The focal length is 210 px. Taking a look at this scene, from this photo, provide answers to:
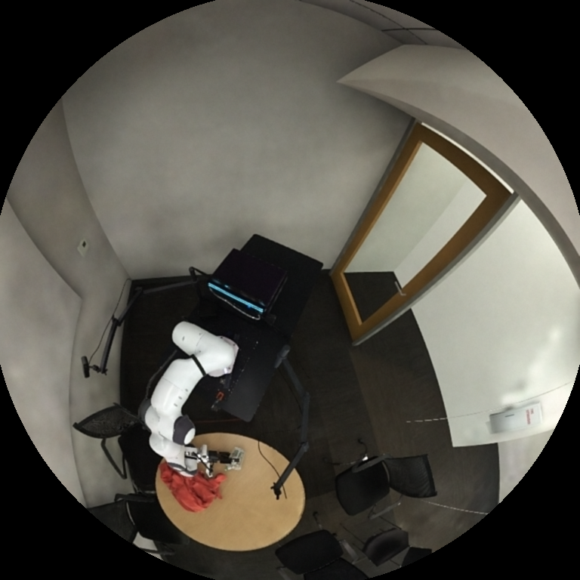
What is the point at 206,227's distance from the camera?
1.678 m

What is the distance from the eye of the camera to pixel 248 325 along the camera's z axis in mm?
1167

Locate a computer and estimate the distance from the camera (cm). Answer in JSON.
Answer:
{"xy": [236, 267], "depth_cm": 117.4}

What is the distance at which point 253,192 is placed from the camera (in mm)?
1488

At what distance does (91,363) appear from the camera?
1015mm

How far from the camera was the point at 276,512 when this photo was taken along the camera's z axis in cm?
70.7

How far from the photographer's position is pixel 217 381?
95.8 cm

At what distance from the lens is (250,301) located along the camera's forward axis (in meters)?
1.073

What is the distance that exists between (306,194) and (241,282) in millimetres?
989

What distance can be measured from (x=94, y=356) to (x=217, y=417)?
1.220 m

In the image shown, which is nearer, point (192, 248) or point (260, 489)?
point (260, 489)

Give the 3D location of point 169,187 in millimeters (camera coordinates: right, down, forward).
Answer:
(-909, -773, 1240)

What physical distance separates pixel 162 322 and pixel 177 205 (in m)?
1.247

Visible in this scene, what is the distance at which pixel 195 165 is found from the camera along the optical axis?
1.158m

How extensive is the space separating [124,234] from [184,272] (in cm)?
82.7

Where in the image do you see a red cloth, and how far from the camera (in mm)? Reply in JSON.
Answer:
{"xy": [191, 492], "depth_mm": 643}

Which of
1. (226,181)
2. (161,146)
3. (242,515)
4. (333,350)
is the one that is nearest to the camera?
(242,515)

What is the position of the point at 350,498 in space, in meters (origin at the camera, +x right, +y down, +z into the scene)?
(0.465, 1.611, 0.962)

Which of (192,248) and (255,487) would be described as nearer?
(255,487)

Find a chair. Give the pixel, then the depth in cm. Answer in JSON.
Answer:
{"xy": [143, 458], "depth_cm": 84.7}
